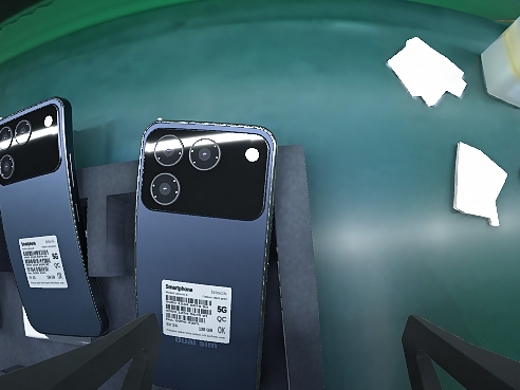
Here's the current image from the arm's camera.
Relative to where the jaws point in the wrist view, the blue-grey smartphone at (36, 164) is 2.3 inches up.
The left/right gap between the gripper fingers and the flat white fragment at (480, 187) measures 6.0 inches right.
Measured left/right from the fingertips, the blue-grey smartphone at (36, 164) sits 6.2 inches left.
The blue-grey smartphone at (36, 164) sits 5.5 inches from the camera.
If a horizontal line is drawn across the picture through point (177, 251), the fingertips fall below it.
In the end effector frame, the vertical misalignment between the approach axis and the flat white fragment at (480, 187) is 1.1 inches up.
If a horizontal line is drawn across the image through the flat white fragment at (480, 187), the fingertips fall below it.
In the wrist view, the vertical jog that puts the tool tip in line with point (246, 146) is 2.3 inches up.
